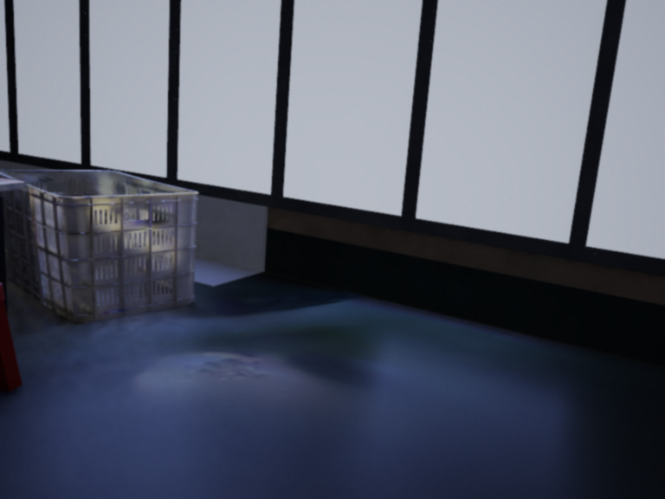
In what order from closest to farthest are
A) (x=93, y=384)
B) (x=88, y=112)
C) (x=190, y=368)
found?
(x=93, y=384)
(x=190, y=368)
(x=88, y=112)

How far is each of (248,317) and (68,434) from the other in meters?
0.870

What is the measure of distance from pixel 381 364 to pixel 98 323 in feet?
2.937

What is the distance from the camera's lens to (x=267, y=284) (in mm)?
2563

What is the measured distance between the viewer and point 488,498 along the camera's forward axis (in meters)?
1.229

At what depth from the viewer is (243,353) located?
184.2 cm

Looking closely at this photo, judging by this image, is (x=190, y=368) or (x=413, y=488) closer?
(x=413, y=488)

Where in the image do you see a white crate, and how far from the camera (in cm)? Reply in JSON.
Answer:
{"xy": [80, 288], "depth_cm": 193.8}

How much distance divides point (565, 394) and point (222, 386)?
921mm

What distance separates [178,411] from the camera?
1479mm

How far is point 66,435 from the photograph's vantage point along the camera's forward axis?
1.340 meters

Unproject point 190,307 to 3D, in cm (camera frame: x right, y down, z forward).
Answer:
(-49.2, 20.3, 220.8)

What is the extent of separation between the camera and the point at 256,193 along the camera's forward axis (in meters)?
2.692

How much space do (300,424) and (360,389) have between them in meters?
0.257

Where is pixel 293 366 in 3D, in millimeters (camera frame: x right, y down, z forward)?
(-108, 328, 1777)

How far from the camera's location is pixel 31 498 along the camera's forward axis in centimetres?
112.6

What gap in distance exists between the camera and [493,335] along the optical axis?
2158 millimetres

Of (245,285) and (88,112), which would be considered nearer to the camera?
(245,285)
